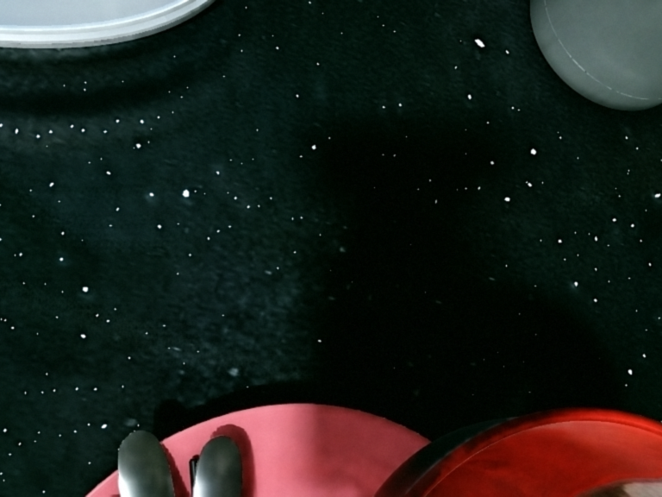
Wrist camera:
From this vantage point, how far off is point <50, 356> (centimeters)?
Answer:
Depth: 24.2 cm.
From this vantage point, how far off is point <70, 416> (centimeters)?
Answer:
Depth: 23.9 cm.
From this vantage point, how far off is point <579, 438> (centimeters)?
Answer:
Depth: 17.1 cm.
